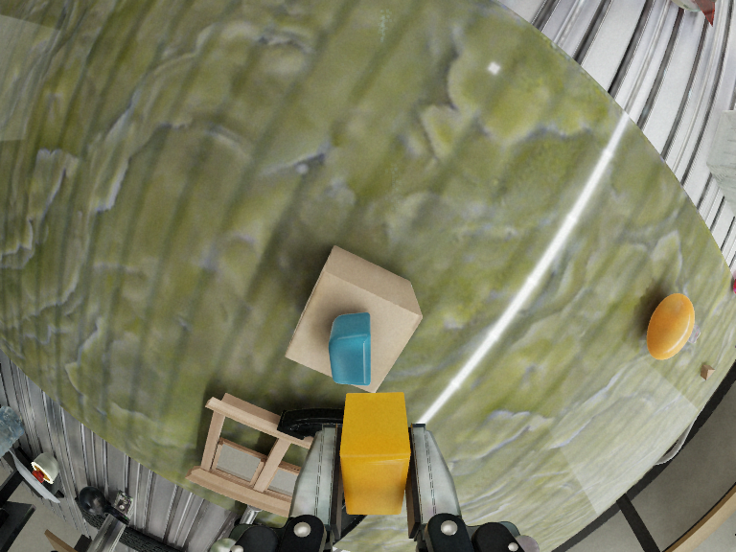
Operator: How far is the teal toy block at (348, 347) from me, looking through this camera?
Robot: ~6.3 in.
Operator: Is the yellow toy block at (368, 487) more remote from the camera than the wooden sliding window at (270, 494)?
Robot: No.
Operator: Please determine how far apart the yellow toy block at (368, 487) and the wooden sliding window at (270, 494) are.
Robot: ~11.8 in.
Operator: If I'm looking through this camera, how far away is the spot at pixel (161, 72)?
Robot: ~7.5 in.
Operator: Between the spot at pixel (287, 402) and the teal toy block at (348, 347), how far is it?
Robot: ~6.2 in.
